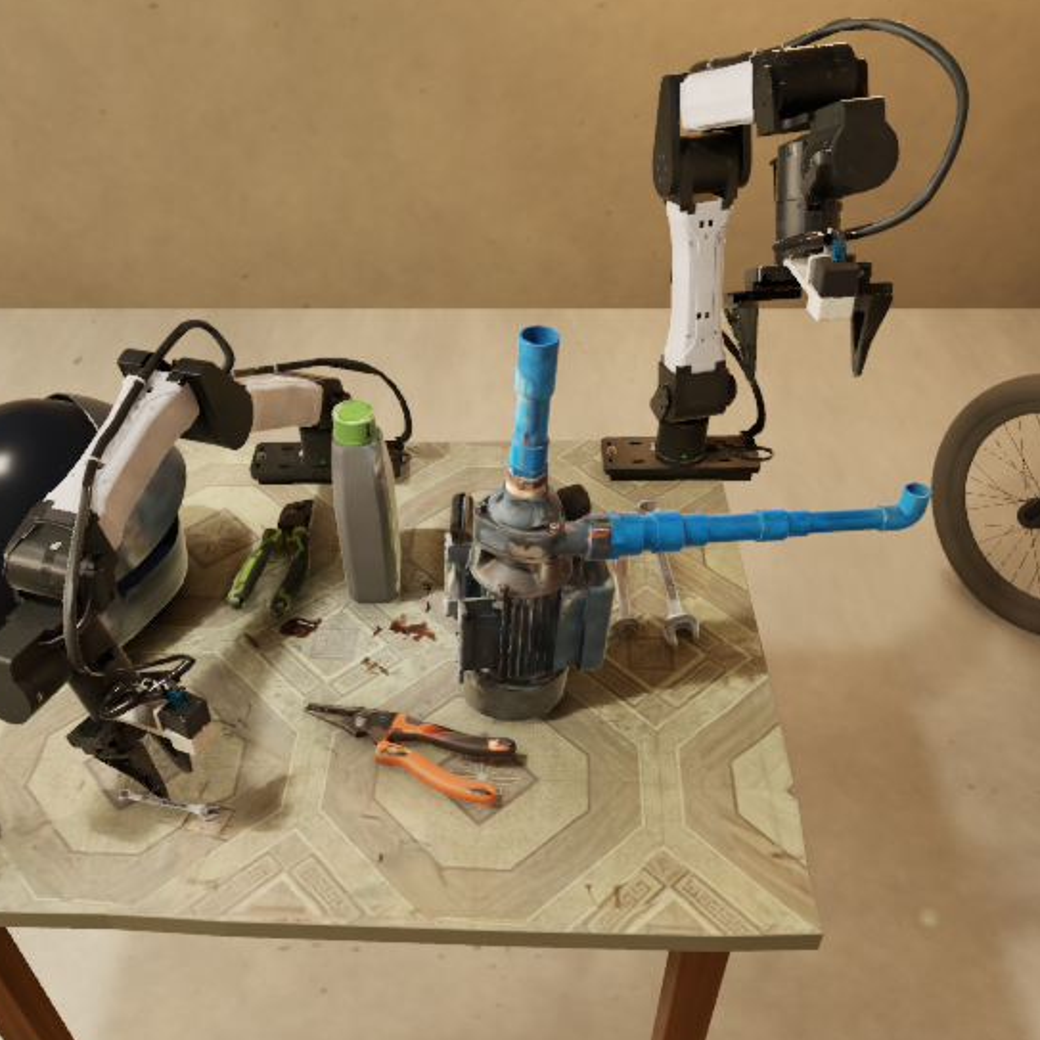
the grey plastic jug at <366, 464> width, estimated: 63mm
depth to the orange handled pliers at <403, 730>: 1127mm
the water pump z-depth: 1035mm
depth at the grey plastic jug at <366, 464>: 1142mm
